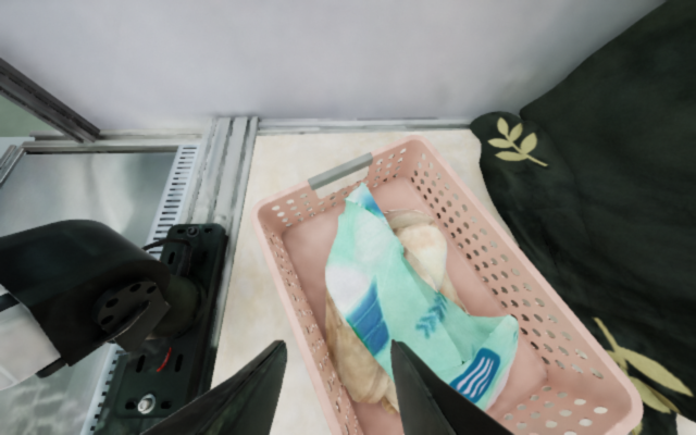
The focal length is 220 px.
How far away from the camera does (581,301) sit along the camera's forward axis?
0.25m

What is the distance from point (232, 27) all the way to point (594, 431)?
0.52 metres

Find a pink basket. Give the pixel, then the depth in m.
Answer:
[311, 241], 0.289 m

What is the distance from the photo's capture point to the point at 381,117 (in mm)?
395

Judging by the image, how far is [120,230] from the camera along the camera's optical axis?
34.8 cm

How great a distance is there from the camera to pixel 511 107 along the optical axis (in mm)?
388

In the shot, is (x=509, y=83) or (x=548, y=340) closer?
(x=548, y=340)

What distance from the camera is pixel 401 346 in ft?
0.34

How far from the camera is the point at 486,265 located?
0.28 meters

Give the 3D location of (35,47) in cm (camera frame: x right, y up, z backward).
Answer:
(-40.9, 22.3, -29.4)

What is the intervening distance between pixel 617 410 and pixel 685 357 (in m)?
0.09

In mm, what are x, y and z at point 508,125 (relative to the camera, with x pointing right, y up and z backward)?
(254, 145, -355)

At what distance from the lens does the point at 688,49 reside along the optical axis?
0.710 feet

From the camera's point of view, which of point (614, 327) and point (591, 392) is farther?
point (614, 327)

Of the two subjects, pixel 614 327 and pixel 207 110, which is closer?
pixel 614 327

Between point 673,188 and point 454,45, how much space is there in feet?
0.91

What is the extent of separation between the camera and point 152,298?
17.4cm

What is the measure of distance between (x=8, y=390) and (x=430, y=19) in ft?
2.21
